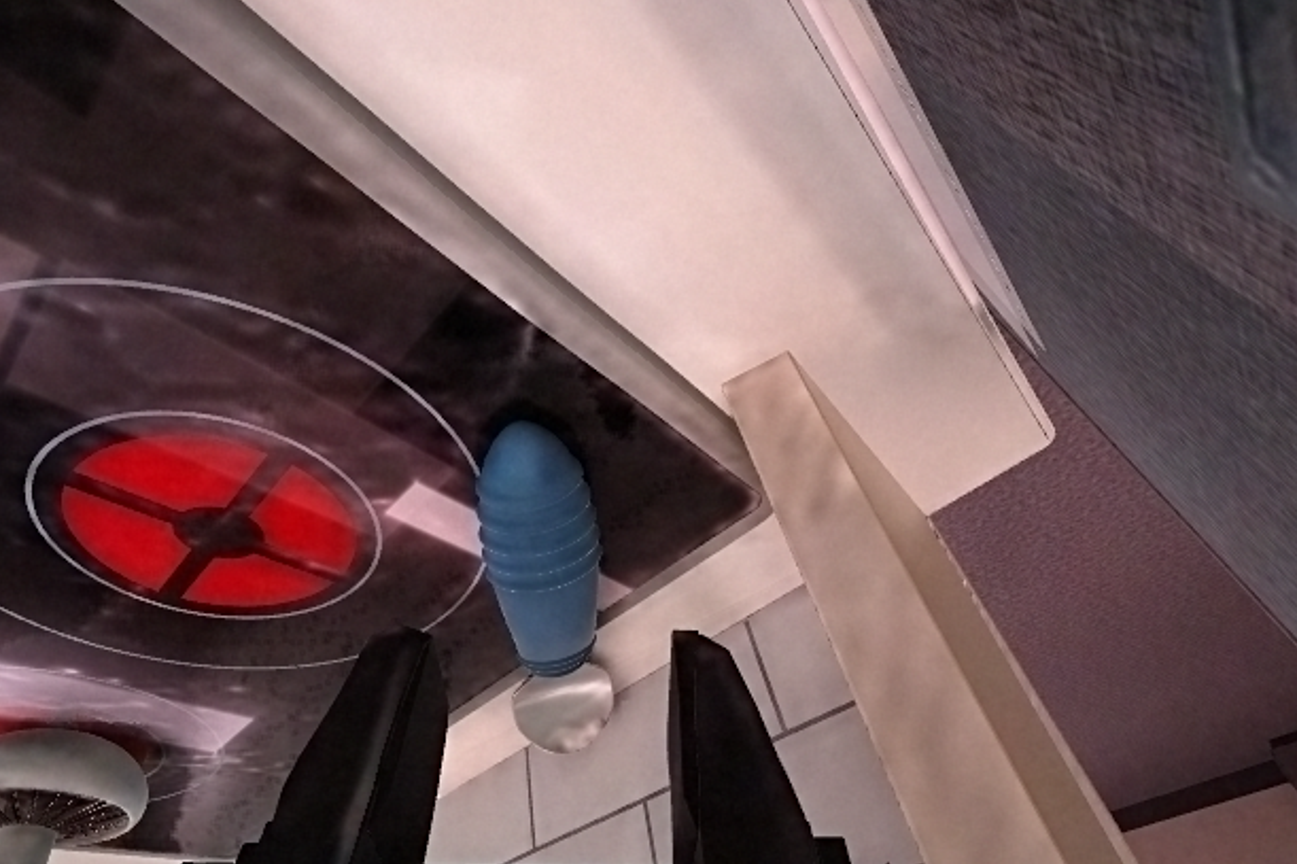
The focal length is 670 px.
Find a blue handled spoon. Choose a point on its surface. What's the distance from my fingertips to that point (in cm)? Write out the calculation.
Where the fingertips would meet: pixel (555, 672), depth ≈ 12.6 cm
Blue handled spoon: pixel (527, 536), depth ≈ 12.6 cm
Ahead = object depth − fingertip depth = 12.6 − 12.6 = 0.0 cm
Right of the fingertips ≈ -0.6 cm
Down from the fingertips ≈ -2.5 cm
Straight-line distance = √(ahead² + right² + down²) = √(0.0² + (-0.6)² + (-2.5)²) = 2.6 cm
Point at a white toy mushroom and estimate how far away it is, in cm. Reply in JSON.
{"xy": [28, 788], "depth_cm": 15.9}
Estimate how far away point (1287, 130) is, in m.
0.17
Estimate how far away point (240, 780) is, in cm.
21.8
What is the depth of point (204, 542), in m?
0.14
